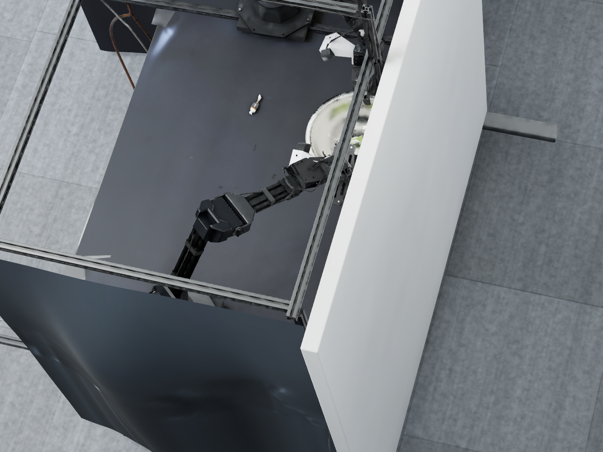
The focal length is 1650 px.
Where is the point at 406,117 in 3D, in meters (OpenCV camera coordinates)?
(0.235, -0.243, 3.697)

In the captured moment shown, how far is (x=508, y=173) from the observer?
4934mm

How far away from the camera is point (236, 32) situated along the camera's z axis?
14.396ft

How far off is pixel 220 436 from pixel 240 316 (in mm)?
815

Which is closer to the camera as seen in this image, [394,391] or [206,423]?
[206,423]

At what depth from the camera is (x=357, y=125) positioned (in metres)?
4.216

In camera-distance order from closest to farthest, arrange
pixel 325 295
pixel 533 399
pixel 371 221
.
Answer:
pixel 325 295 < pixel 371 221 < pixel 533 399

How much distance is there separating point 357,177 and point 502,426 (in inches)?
56.11

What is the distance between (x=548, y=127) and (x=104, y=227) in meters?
1.484

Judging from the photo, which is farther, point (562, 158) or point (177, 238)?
point (562, 158)

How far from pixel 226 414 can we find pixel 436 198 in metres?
0.859

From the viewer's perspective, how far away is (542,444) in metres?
4.572

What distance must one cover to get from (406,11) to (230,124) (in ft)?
2.721

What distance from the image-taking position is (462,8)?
4153 millimetres

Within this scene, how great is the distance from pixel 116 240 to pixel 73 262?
30.29 inches

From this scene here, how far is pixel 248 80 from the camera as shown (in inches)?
170.09

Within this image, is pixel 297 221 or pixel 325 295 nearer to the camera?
pixel 325 295

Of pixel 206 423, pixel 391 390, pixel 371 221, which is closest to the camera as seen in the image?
pixel 371 221

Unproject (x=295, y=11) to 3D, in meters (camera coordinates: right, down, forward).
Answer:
(-0.015, -0.563, 4.321)

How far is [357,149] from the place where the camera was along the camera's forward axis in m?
4.188

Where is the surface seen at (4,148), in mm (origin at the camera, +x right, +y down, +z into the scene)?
(-933, -245, 5190)

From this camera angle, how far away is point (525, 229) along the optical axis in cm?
485.1

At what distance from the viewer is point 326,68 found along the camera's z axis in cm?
430.6
